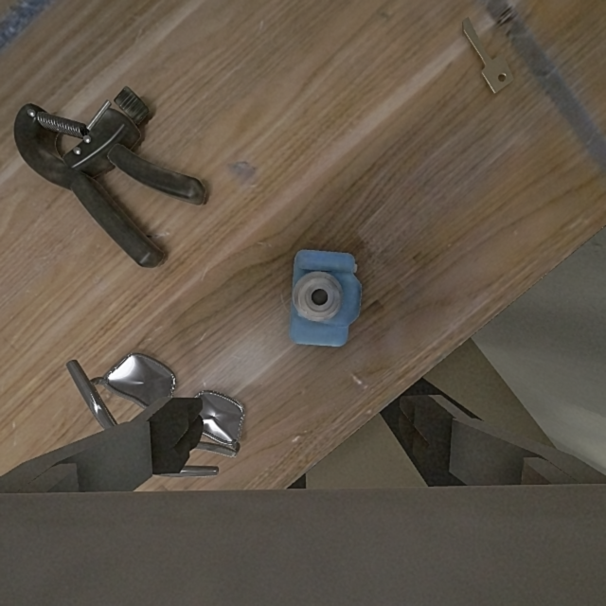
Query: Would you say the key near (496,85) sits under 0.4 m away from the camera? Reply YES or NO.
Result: YES
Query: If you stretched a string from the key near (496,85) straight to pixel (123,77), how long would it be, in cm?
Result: approximately 33.3 cm
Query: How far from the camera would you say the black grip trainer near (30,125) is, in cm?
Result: approximately 17.0 cm
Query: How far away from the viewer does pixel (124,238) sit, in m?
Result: approximately 0.177 m
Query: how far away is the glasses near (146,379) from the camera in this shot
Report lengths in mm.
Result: approximately 202 mm
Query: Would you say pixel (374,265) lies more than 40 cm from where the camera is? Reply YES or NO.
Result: NO
